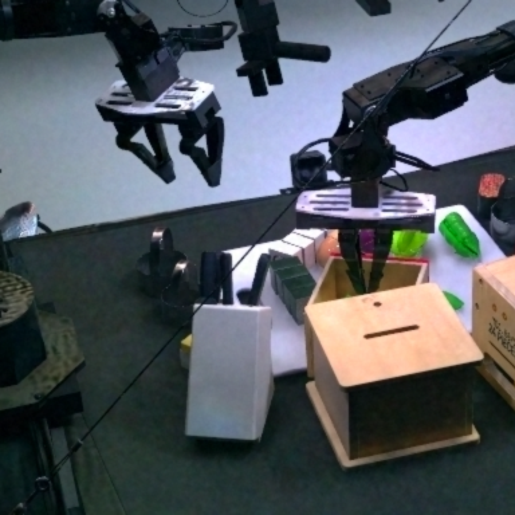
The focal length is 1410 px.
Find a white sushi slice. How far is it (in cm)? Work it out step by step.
Position in the image: (302, 242)
Edge pixels: (291, 233), (315, 260)
Apparent span = √((315 − 291)² + (260 − 233)²) = 36 px
Actual span ≈ 4.4 cm
Distance = focal length × actual span ÷ apparent span = 1410 × 4.4 ÷ 36 = 172.3 cm
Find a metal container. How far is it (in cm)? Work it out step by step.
Position in the image: (149, 279)
Edge pixels: (139, 290), (172, 242)
Apparent span = √((172 − 139)² + (290 − 242)²) = 58 px
Actual span ≈ 7.5 cm
Distance = focal length × actual span ÷ apparent span = 1410 × 7.5 ÷ 58 = 182.3 cm
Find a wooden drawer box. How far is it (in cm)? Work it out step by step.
Position in the image: (404, 397)
Edge pixels: (378, 292), (411, 458)
Apparent span = √((411 − 378)² + (458 − 292)²) = 169 px
Actual span ≈ 18.4 cm
Distance = focal length × actual span ÷ apparent span = 1410 × 18.4 ÷ 169 = 153.5 cm
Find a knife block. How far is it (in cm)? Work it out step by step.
Position in the image: (232, 388)
Edge pixels: (227, 441), (236, 304)
Apparent span = √((236 − 227)² + (441 − 304)²) = 137 px
Actual span ≈ 14.2 cm
Distance = focal length × actual span ÷ apparent span = 1410 × 14.2 ÷ 137 = 146.1 cm
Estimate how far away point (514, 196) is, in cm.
191.3
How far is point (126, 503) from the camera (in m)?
1.413
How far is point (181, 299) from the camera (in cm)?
170.8
